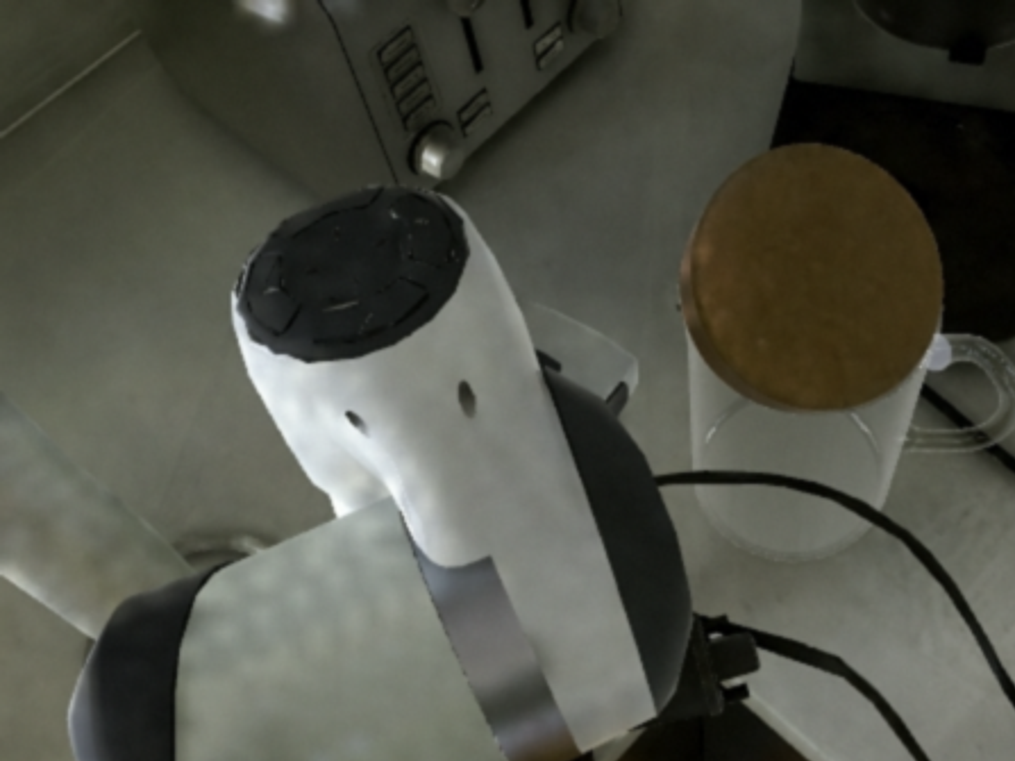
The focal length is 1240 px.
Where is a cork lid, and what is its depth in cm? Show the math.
Location: (768, 316)
Endpoints: (810, 143), (810, 411)
Apparent size = 411 − 143 = 268 px
Real size ≈ 11.6 cm
Depth = focal length × real size / apparent size = 1240 × 11.6 / 268 = 53.7 cm
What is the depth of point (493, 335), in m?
0.350
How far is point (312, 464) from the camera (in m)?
0.387
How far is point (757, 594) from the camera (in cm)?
70.0
